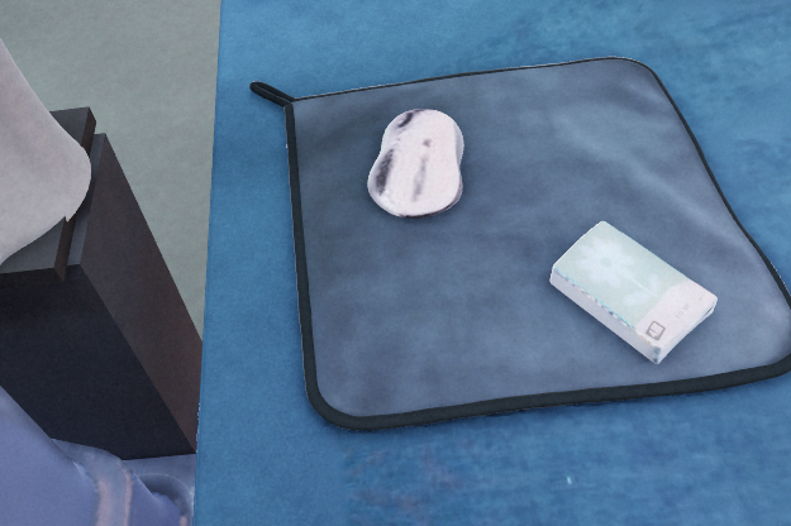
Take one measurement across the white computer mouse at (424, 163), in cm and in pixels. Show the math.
Real span: about 6.0 cm
Edge pixels: (374, 162), (459, 164)
Span in the image = sqrt((459 - 374)^2 + (164 - 162)^2) = 85 px
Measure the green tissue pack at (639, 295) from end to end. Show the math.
Real span: about 8.3 cm
Edge pixels: (573, 244), (688, 332)
Span in the image = sqrt((688 - 573)^2 + (332 - 244)^2) = 145 px
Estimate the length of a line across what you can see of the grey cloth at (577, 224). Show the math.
Real span: about 29.6 cm
Edge pixels: (295, 258), (731, 207)
Span in the image = sqrt((731 - 295)^2 + (258 - 207)^2) = 439 px
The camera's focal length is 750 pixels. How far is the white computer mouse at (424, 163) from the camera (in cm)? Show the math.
Distance = focal length * real span / span in the image = 750 * 6.0 / 85 = 52.9 cm
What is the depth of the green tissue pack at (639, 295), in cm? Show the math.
Distance = focal length * real span / span in the image = 750 * 8.3 / 145 = 42.9 cm
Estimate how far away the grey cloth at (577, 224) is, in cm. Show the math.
Distance = focal length * real span / span in the image = 750 * 29.6 / 439 = 50.6 cm
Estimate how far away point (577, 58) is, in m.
0.62
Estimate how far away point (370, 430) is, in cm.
44.0
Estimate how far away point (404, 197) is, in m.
0.52
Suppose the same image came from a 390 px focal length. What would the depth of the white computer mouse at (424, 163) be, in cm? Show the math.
Distance = focal length * real span / span in the image = 390 * 6.0 / 85 = 27.5 cm
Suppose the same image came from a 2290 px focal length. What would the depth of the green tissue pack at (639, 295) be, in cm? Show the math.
Distance = focal length * real span / span in the image = 2290 * 8.3 / 145 = 131.1 cm
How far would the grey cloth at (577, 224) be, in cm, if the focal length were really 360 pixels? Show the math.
Distance = focal length * real span / span in the image = 360 * 29.6 / 439 = 24.3 cm
